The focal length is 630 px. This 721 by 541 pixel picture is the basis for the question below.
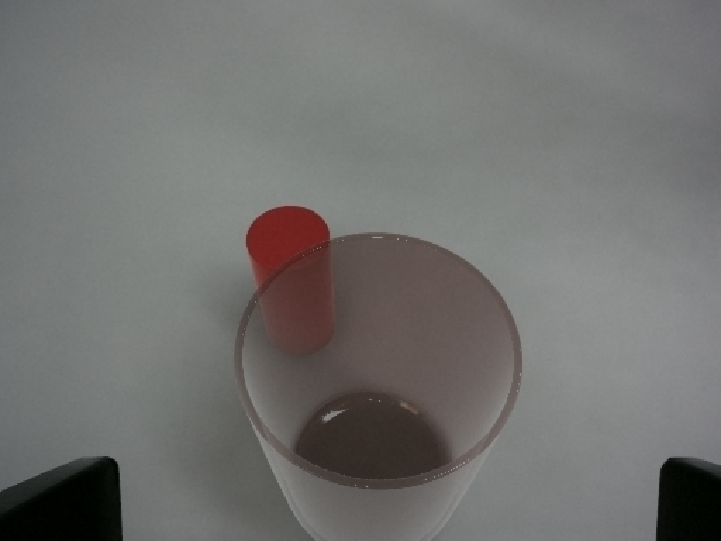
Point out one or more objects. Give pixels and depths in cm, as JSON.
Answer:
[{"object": "clear cup", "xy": [354, 351], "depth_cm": 21.0}]

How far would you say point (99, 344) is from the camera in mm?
252

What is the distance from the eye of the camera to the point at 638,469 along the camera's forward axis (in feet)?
0.730

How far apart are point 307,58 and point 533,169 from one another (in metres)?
0.144

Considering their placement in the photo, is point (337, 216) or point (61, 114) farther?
point (61, 114)

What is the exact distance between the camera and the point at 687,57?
36.0cm

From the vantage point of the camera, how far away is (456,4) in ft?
1.281

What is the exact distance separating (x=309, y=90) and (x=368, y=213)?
0.304 feet

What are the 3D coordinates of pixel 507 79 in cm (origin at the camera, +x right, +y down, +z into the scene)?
(8.1, -10.5, 34.8)

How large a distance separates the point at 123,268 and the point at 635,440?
0.216m

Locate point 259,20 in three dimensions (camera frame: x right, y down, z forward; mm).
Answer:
(-61, -150, 381)

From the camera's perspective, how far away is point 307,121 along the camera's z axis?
12.91 inches

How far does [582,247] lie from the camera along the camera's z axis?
0.919 feet

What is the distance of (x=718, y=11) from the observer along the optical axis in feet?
1.267

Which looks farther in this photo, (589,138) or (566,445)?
(589,138)

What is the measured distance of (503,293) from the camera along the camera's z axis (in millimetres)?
266

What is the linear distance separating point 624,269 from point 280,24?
0.242 meters

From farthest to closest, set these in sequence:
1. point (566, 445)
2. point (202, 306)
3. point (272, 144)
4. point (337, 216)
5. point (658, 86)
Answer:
point (658, 86) > point (272, 144) > point (337, 216) > point (202, 306) > point (566, 445)
